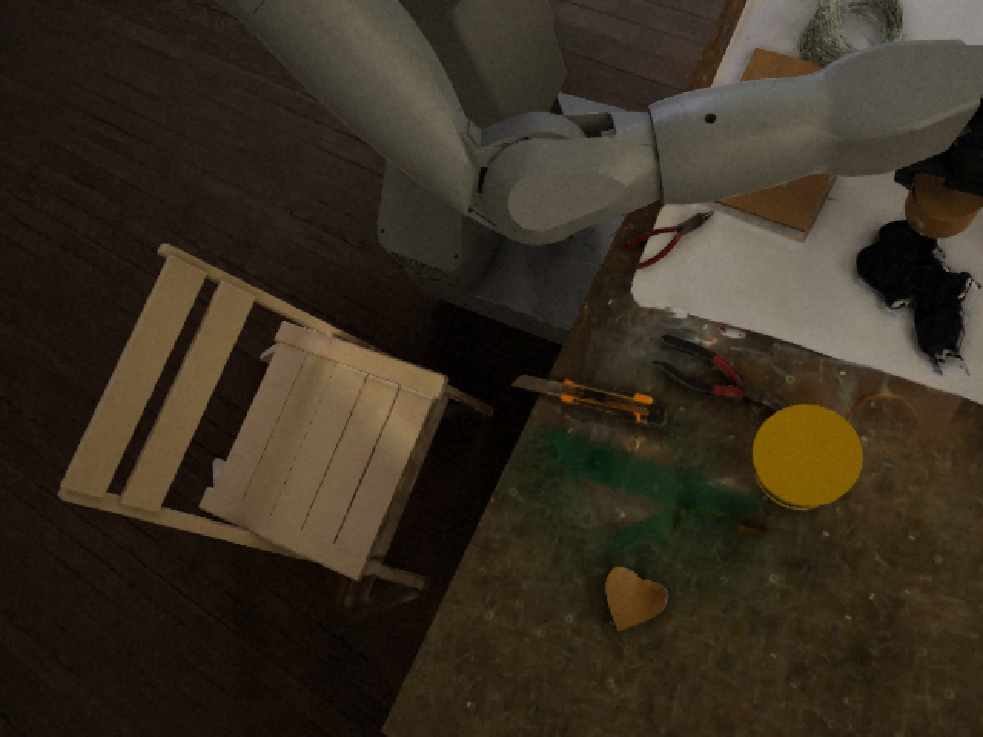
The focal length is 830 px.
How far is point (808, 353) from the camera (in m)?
1.085
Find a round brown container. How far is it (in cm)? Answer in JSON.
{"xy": [930, 229], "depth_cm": 95.7}
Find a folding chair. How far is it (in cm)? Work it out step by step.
Pixel: (350, 430)
Opposite edges: (240, 544), (331, 325)
Size in pixels = √((331 - 240)² + (544 - 325)²) = 237 px
Real size ≈ 45.5 cm
Depth = focal length × real size / size in pixels = 830 × 45.5 / 237 = 159.3 cm
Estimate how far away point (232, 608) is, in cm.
205.4
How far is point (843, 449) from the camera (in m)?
0.927
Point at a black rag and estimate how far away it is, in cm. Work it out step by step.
Pixel: (903, 252)
Opposite edges: (878, 233), (964, 333)
Size in pixels = √((964 - 878)² + (333 - 233)²) = 132 px
Real size ≈ 16.4 cm
Depth = focal length × real size / size in pixels = 830 × 16.4 / 132 = 103.1 cm
